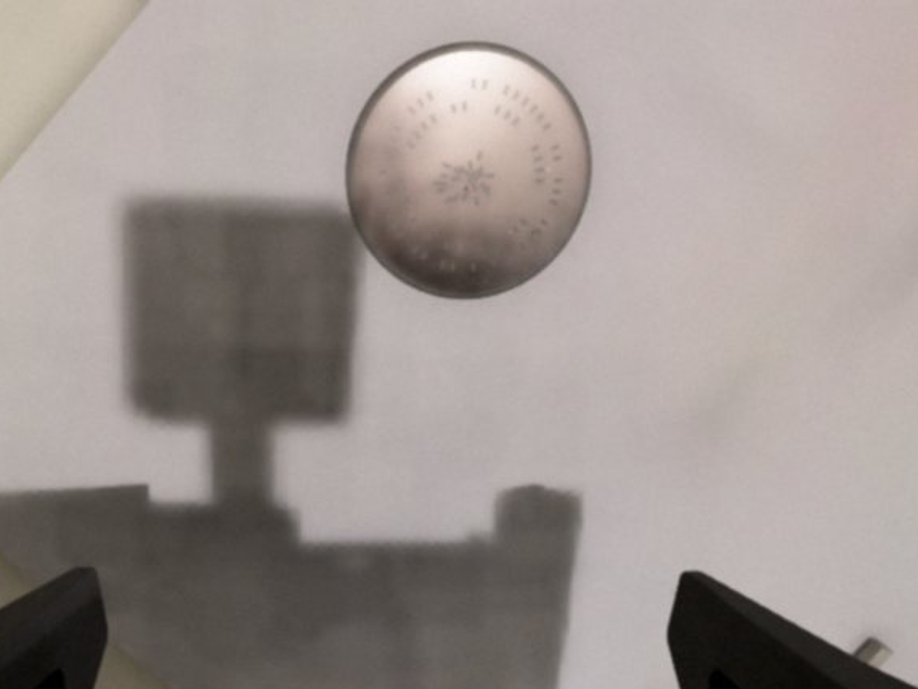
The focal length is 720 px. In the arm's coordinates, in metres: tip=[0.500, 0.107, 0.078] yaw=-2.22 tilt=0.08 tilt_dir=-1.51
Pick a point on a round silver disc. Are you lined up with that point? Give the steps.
Round silver disc: at (474, 171)
Spot straight below the gripper: (375, 423)
Error right in the image ≈ 0.019 m
Error up in the image ≈ 0.059 m
Image right, in the arm's axes = (cos(yaw), sin(yaw)) = (cos(-2.22), sin(-2.22)) = (-0.605, -0.797)
Image up, in the arm's axes = (-sin(yaw), cos(yaw)) = (0.797, -0.605)
Move = error right · image right + error up · image up = 0.019 · (-0.605, -0.797) + 0.059 · (0.797, -0.605) = (0.036, -0.051) m
Target = tip + move = (0.500, 0.107) + (0.036, -0.051) = (0.536, 0.056) m
Distance to move = √(0.036² + (-0.051)²) = 0.062 m
Lined up (within 0.02 m)? 0.062 ≥ 0.02, so no
